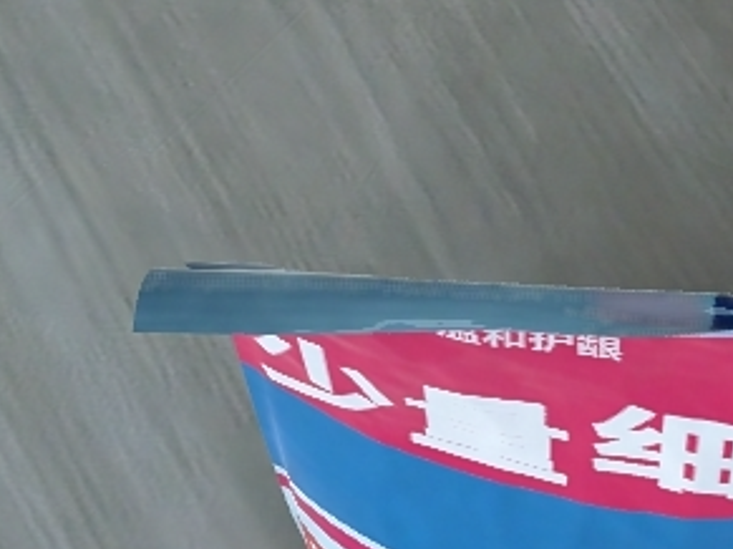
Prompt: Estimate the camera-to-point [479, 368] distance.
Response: 53.5 centimeters

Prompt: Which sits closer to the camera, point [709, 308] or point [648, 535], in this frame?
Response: point [709, 308]

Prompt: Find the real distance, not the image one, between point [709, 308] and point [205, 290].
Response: 8.0 centimeters

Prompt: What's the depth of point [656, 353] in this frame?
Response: 51.5 centimeters

